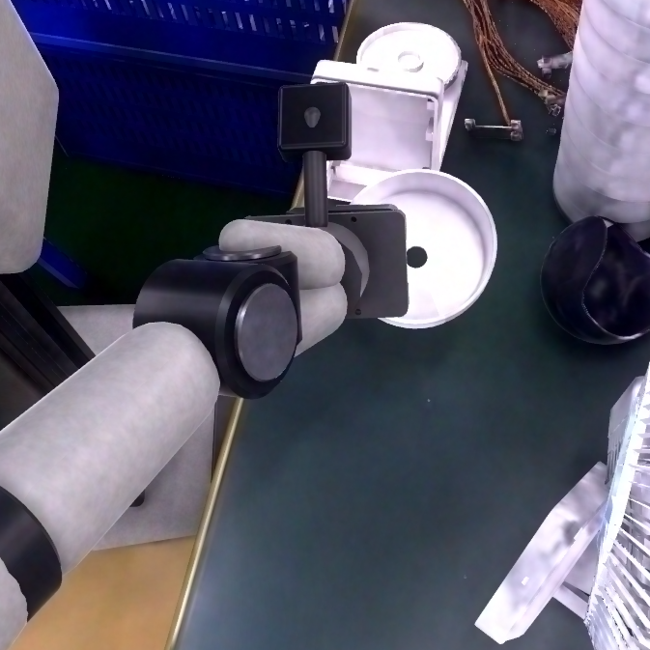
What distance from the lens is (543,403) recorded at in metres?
0.88

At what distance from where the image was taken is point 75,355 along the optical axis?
126.6 centimetres

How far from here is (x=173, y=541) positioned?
1363 mm

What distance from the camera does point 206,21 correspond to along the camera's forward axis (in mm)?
1478

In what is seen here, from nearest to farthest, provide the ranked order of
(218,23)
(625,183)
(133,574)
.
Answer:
(625,183)
(133,574)
(218,23)

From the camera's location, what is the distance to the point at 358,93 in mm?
884

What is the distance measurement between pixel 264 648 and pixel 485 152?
0.46 m

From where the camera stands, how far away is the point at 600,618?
1.446ft

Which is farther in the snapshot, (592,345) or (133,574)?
(133,574)

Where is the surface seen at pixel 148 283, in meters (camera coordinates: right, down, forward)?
(-0.084, -0.020, 0.527)

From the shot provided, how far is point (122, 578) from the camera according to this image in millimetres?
1334

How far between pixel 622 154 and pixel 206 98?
0.96 meters

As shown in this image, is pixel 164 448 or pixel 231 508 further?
pixel 231 508

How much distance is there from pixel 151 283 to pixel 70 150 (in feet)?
4.89

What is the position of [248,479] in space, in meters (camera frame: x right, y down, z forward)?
(-0.061, 0.123, 0.881)

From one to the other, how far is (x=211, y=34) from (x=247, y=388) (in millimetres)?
1078

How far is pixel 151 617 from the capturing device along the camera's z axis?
50.65 inches
